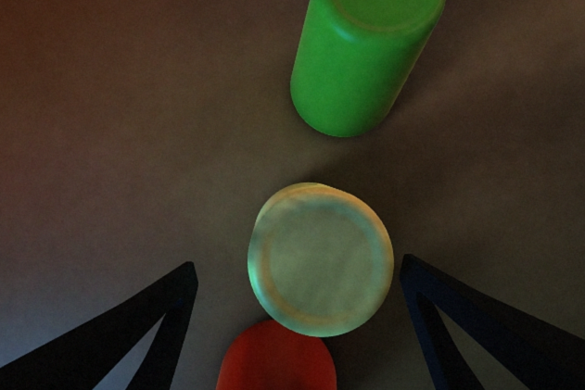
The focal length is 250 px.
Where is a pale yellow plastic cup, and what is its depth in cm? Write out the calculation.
Position in the image: (320, 241)
Edge pixels: (296, 332), (343, 191)
Size in pixels = √((343 - 296)² + (332 - 191)²) = 149 px
Physical size ≈ 5.3 cm
Distance from the camera = focal length · physical size / size in pixels = 250 · 5.3 / 149 = 8.9 cm
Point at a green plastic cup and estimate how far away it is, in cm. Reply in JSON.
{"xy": [363, 33], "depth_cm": 10.0}
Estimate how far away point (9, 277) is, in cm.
17.8
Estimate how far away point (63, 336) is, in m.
0.060
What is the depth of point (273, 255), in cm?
9.3
